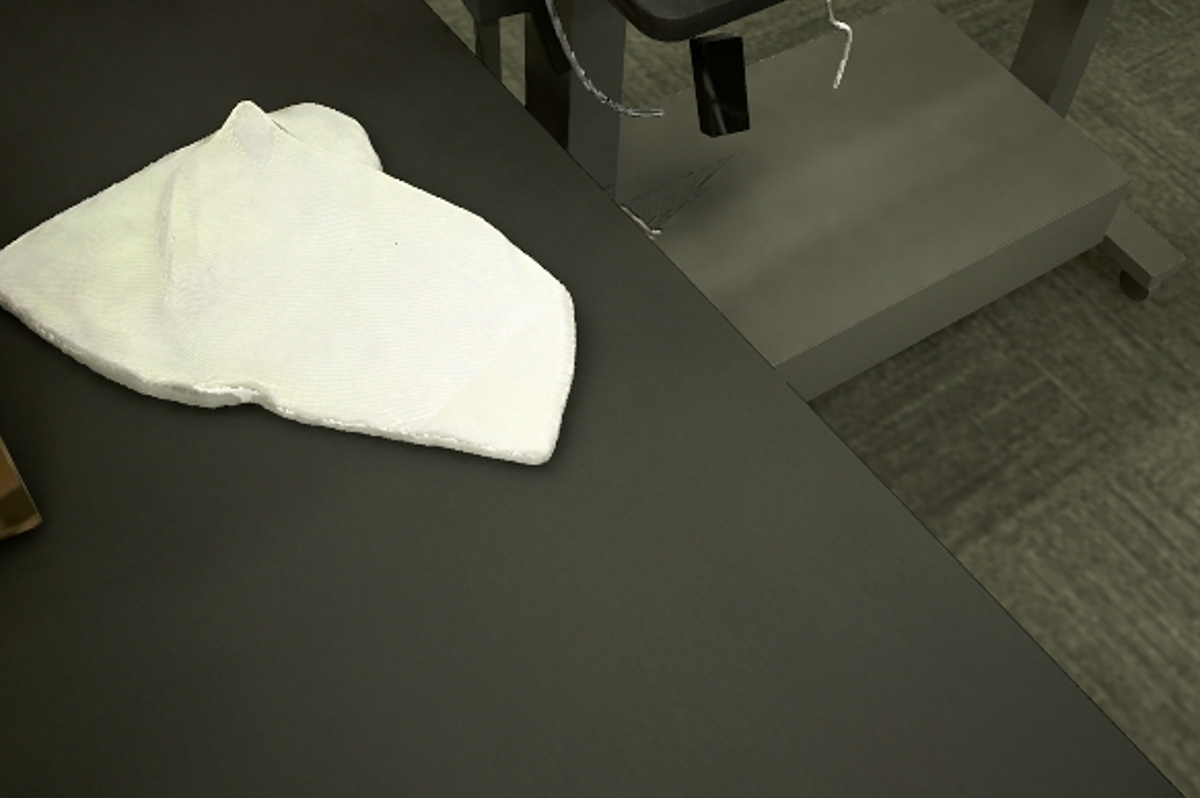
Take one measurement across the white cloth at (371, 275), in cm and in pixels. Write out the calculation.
Physical span ≈ 32.4 cm
Opposite edges: (49, 218), (573, 311)
Span in the image = √((573 − 49)² + (311 − 218)²) = 532 px
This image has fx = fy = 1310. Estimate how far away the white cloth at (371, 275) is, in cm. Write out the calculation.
Depth = focal length × physical span / span in the image = 1310 × 32.4 / 532 = 79.8 cm
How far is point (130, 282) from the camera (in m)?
0.768
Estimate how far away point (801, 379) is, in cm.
150.3
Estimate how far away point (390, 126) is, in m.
0.886
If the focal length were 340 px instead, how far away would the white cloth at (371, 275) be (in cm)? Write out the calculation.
Depth = focal length × physical span / span in the image = 340 × 32.4 / 532 = 20.7 cm
